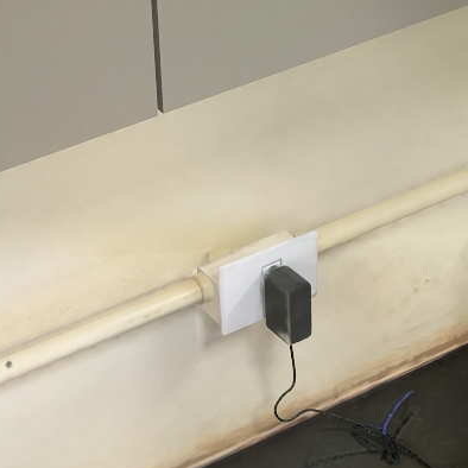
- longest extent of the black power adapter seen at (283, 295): 7 centimeters
